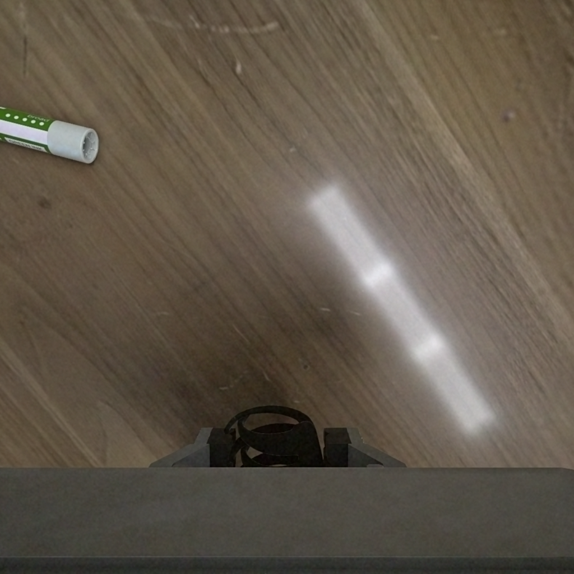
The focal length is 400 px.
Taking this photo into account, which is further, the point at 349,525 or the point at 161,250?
the point at 161,250

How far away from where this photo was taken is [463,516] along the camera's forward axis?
10.1 centimetres

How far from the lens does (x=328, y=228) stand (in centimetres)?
23.2

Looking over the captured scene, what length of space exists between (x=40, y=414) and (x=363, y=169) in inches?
9.41

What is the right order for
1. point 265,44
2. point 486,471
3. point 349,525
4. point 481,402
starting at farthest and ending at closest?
1. point 481,402
2. point 265,44
3. point 486,471
4. point 349,525

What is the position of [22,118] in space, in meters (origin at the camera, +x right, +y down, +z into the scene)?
(-0.137, -0.087, 0.208)

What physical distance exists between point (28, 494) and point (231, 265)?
14.6 cm

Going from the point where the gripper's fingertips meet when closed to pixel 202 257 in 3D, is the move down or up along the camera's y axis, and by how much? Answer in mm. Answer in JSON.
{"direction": "up", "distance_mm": 85}

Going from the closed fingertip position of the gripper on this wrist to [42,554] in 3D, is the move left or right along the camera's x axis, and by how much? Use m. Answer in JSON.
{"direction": "left", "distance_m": 0.051}

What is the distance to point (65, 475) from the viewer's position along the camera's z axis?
11.8 cm

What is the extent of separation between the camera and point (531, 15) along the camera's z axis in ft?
0.728

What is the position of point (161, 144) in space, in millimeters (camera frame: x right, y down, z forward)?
(-71, -80, 226)

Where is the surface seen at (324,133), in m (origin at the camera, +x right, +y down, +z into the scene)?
(0.021, -0.086, 0.227)

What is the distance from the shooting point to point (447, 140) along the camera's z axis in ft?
0.747

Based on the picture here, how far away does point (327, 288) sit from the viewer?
23.5 cm

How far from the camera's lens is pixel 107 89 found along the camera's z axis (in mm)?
223

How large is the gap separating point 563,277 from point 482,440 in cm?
10.8

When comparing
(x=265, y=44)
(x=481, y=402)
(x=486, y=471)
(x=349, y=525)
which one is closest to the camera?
(x=349, y=525)

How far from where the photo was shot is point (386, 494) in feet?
0.362

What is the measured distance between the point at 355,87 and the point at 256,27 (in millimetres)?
63

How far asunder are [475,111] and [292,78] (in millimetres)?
105

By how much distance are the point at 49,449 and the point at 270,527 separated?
0.205 m

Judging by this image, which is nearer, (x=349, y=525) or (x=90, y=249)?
(x=349, y=525)

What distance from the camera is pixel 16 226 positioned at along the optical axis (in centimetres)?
23.0

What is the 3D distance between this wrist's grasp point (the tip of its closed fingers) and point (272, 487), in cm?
6.5

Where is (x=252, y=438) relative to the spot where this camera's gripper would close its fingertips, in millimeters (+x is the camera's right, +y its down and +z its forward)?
(-10, -10, -21)
